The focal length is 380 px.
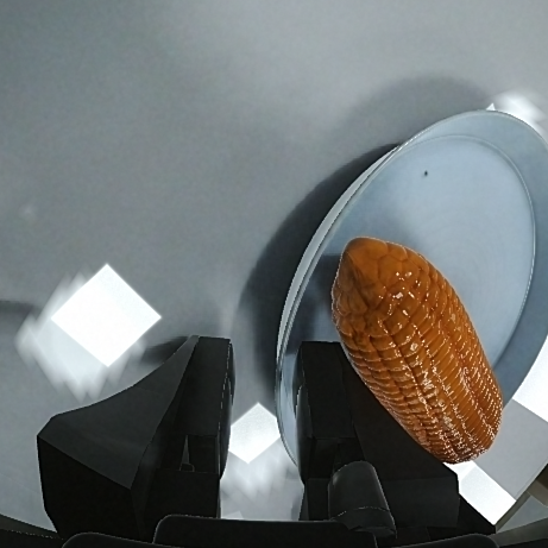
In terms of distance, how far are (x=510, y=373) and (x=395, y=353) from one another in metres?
0.143

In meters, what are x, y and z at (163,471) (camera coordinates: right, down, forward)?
(-0.020, 0.036, 0.061)

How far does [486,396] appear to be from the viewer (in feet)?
0.427

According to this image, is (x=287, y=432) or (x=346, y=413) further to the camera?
(x=287, y=432)

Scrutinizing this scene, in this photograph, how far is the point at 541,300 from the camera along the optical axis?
18.6 cm

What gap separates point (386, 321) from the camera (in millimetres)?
103

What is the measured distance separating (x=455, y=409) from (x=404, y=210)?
7.5 cm

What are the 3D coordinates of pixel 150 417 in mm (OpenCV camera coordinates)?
(-23, 27, 65)

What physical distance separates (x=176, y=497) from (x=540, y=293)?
21.6cm

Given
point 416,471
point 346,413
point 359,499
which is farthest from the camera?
point 346,413

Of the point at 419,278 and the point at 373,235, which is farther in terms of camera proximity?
the point at 373,235

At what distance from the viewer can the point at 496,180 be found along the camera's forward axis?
0.150 meters

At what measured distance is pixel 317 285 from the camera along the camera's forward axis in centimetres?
13.0

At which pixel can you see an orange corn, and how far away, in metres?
[405,298], 0.101 metres

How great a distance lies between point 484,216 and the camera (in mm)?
154

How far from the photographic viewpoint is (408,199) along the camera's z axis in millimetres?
132

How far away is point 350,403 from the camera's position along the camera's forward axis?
8.9 cm

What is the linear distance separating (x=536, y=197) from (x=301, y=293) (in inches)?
5.73
